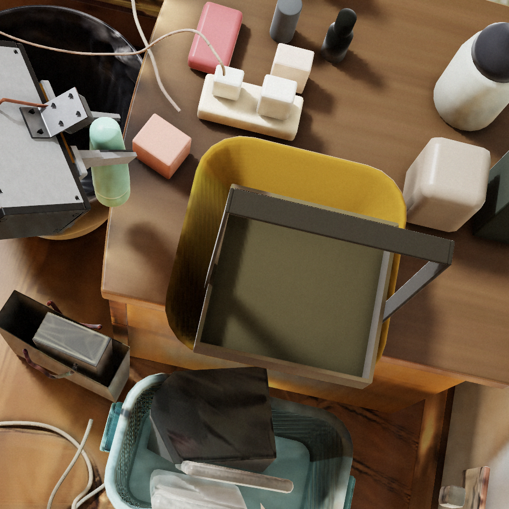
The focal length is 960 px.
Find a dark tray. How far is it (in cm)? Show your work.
Location: (276, 252)
Edges: (209, 267), (396, 311)
Apparent size = sqrt((396 - 209)**2 + (311 - 267)**2) = 192 px
Real size ~ 18.0 cm
Depth = focal length * real size / apparent size = 960 * 18.0 / 192 = 90.0 cm
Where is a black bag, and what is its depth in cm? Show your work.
Location: (199, 401)
Edges: (210, 462), (219, 368)
Apparent size = sqrt((219 - 210)**2 + (462 - 368)**2) = 94 px
Real size ~ 12.1 cm
Depth = focal length * real size / apparent size = 960 * 12.1 / 94 = 123.6 cm
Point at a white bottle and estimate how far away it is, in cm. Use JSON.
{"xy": [490, 70], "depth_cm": 99.5}
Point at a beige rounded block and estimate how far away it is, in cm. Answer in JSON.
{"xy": [459, 175], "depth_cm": 98.2}
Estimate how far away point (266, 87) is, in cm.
100.1
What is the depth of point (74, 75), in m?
1.37
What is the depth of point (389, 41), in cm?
112.8
